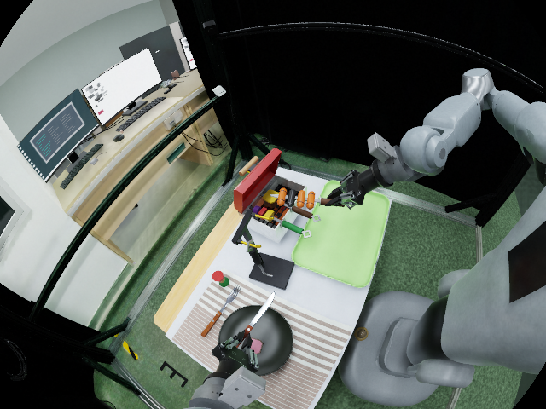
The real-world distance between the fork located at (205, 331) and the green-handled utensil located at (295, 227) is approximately 0.417 m.
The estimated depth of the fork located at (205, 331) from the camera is 0.544 m.
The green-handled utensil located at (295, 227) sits 0.636 m from the camera.
